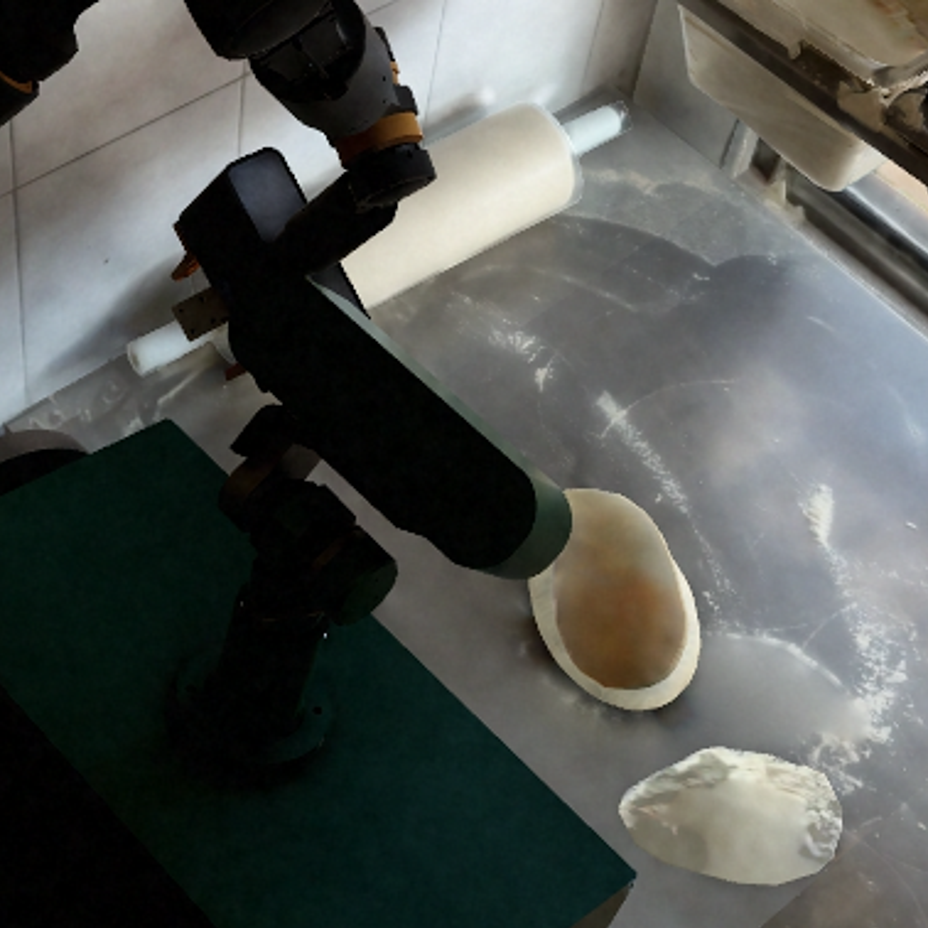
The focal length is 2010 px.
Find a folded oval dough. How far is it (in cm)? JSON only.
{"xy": [634, 587], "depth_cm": 135.1}
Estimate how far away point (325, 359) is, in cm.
76.9
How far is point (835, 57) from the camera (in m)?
1.201
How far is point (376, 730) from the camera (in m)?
0.877
